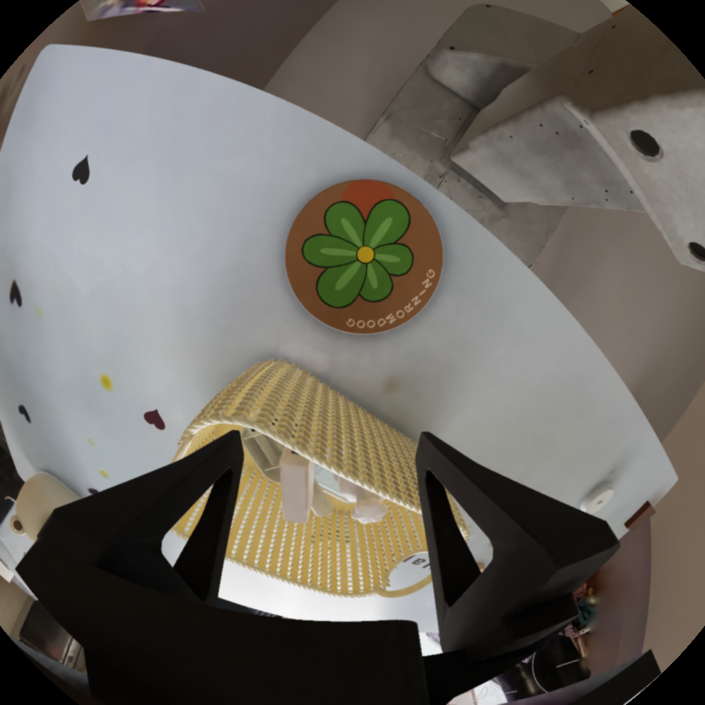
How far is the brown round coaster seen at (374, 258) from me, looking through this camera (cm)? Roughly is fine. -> Its depth is about 18 centimeters.
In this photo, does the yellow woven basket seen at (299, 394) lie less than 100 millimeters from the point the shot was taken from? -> No
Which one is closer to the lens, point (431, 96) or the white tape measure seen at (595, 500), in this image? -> The white tape measure seen at (595, 500) is nearer.
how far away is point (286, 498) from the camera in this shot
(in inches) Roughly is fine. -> Estimated at 7 inches.
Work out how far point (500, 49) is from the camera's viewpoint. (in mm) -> Maybe 313 millimeters.
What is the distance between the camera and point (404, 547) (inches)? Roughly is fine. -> It's 9 inches away.
